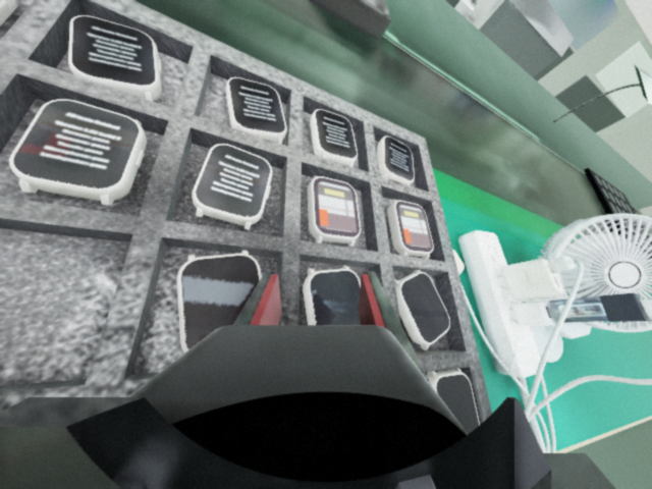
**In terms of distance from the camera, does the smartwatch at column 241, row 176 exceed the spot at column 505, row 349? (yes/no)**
No.

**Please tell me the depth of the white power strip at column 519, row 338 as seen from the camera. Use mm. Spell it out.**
Two hundred seventy millimetres.

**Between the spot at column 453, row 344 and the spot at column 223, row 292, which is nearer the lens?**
The spot at column 223, row 292.

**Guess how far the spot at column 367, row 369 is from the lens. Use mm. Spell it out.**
Eighteen millimetres.

